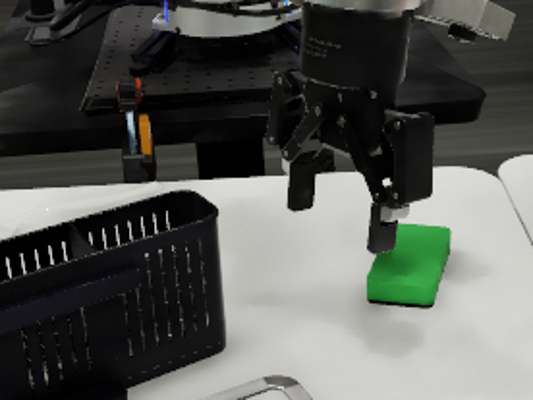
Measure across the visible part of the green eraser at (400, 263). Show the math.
True size ≈ 5.8 cm
Edge pixels: (373, 261), (443, 268)
Size in the image = sqrt((443 - 373)^2 + (268 - 261)^2) = 70 px
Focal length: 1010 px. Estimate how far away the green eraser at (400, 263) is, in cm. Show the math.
Depth = focal length * true size / size in the image = 1010 * 5.8 / 70 = 83.7 cm
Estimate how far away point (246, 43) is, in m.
1.219
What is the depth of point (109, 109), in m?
1.130
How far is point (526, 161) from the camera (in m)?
1.082
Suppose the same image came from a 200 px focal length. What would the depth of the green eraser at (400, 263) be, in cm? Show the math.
Depth = focal length * true size / size in the image = 200 * 5.8 / 70 = 16.6 cm
